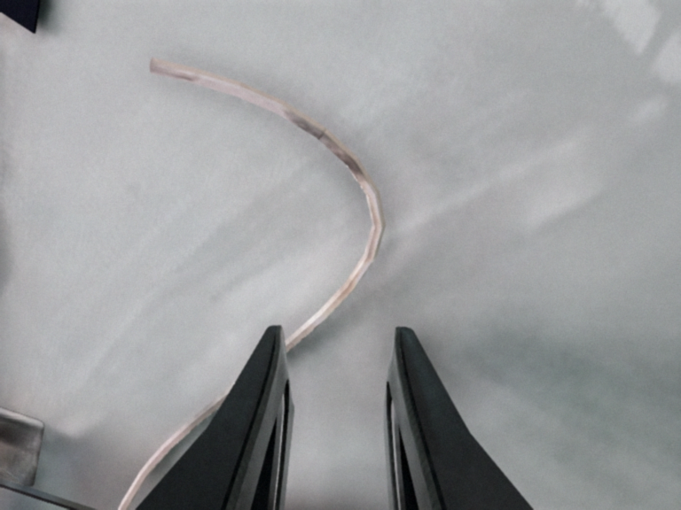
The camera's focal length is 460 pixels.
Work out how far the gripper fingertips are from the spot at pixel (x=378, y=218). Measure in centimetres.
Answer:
3.2 centimetres
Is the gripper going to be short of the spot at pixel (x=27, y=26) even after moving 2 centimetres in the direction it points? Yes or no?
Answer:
yes
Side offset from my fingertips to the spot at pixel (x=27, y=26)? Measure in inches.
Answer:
left by 2.8 inches
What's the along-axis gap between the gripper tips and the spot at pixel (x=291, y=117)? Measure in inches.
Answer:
0.8 inches
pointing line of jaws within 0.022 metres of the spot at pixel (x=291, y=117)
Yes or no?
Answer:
no
